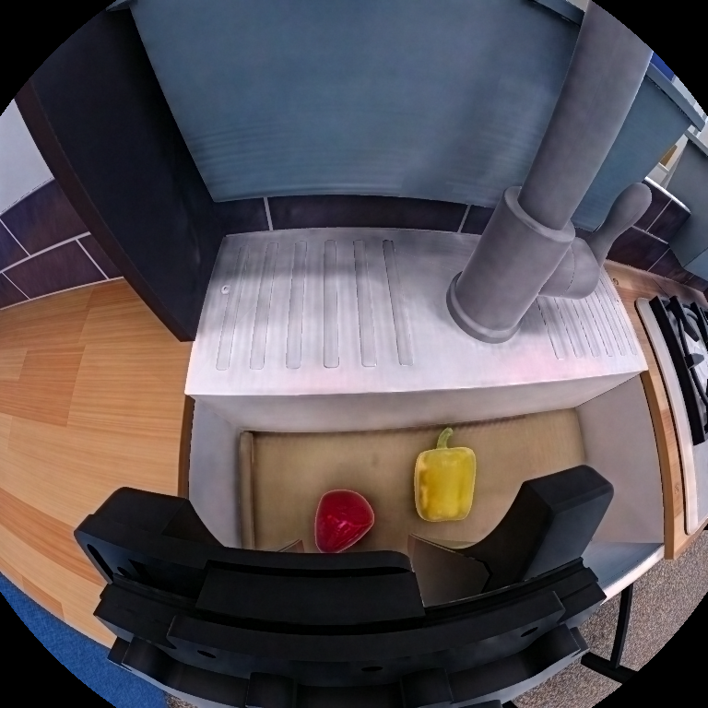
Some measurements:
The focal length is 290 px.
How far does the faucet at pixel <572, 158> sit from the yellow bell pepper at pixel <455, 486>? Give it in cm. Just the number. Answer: 18.3
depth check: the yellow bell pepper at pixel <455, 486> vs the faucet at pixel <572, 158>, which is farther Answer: yellow bell pepper
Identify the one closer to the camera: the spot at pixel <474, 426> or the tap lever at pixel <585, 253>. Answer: tap lever at pixel <585, 253>
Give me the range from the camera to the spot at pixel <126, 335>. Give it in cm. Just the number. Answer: 14.4
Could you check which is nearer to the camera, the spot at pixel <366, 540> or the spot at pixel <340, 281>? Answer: spot at pixel <340, 281>
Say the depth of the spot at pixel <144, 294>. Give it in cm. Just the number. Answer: 10.3
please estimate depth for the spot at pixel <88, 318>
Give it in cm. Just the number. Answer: 14.8
